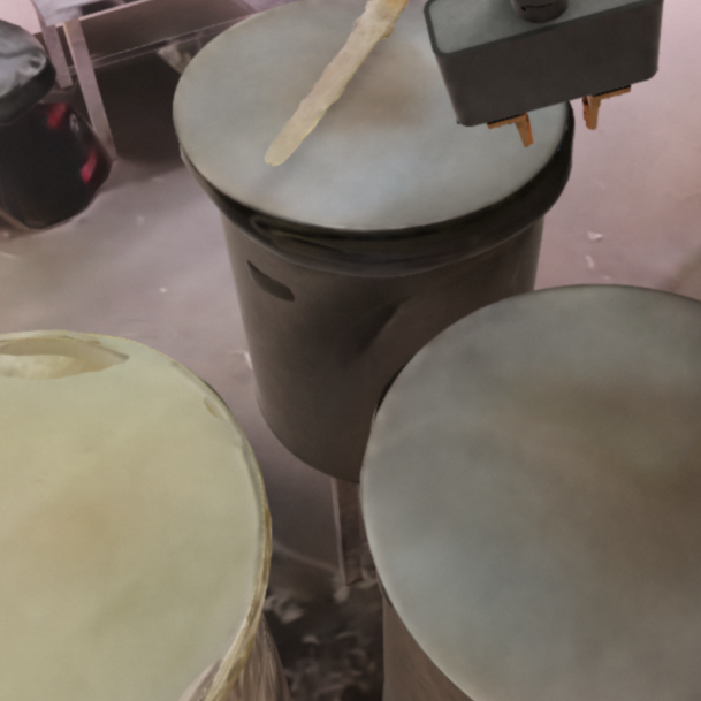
Measured in 3D, the distance from the long wooden spreader at 313,111 to the grey round disc at 630,434 is 406 mm.
In this photo, of the grey round disc at 630,434 and the spot at pixel 540,39, the more distant one is the grey round disc at 630,434.
The long wooden spreader at 313,111 has a depth from the camera of 916 mm.
Along the optical axis, the spot at pixel 332,7 is offset behind the spot at pixel 584,603 by 468 mm.
The range from the camera to the spot at pixel 586,533 is 704 mm.
The 3D distance between the spot at pixel 421,594 and the spot at pixel 530,511 comes to 97 mm.
